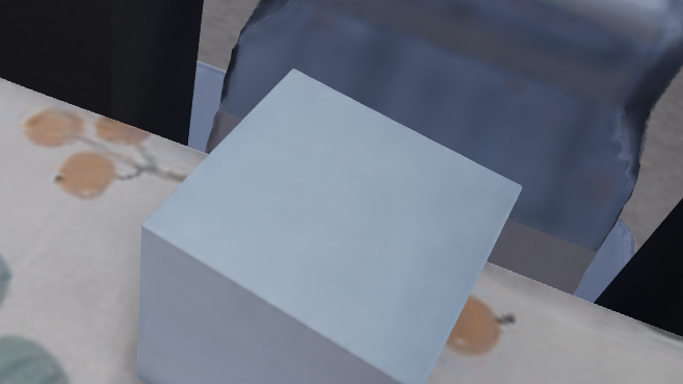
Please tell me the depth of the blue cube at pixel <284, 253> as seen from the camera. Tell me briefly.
Roughly 16.8 centimetres.
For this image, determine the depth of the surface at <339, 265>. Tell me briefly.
Somewhere near 16.9 centimetres.
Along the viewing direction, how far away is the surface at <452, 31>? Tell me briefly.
About 40.8 centimetres from the camera.
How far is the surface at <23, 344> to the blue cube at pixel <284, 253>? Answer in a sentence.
I get 9.5 centimetres.
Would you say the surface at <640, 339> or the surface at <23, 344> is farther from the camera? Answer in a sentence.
The surface at <640, 339> is the more distant one.
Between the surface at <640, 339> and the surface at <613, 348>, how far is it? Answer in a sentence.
I get 1.2 centimetres.
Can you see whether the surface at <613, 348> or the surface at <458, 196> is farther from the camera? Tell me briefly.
The surface at <613, 348>, I'd say.
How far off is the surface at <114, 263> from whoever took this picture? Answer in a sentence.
The surface at <114, 263> sits about 23.3 centimetres away.
